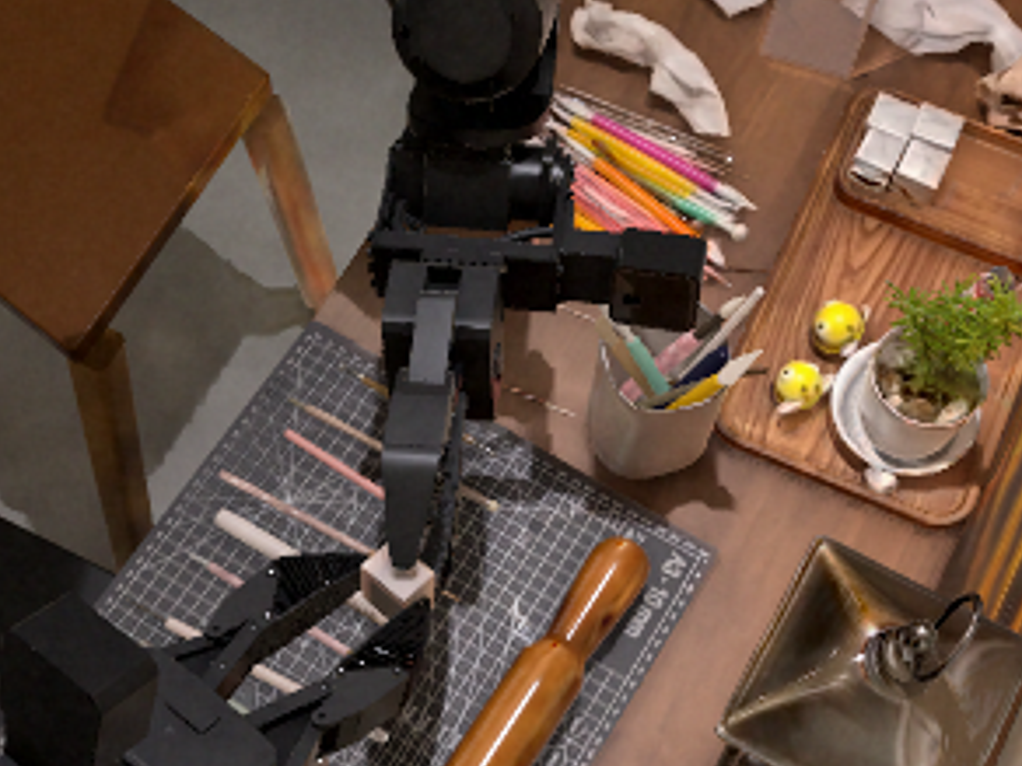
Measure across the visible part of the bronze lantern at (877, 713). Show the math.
True size ~ 12.2 cm
Edges: (752, 657), (985, 762)
Size in pixels = sqrt((985 - 752)**2 + (762 - 657)**2) = 256 px
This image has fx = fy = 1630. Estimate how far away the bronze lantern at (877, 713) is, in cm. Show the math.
Depth = focal length * true size / size in pixels = 1630 * 12.2 / 256 = 77.7 cm
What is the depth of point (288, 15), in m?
2.062
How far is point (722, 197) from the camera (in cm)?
109.9
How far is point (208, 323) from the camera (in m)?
1.892
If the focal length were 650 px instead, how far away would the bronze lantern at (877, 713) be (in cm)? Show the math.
Depth = focal length * true size / size in pixels = 650 * 12.2 / 256 = 31.0 cm
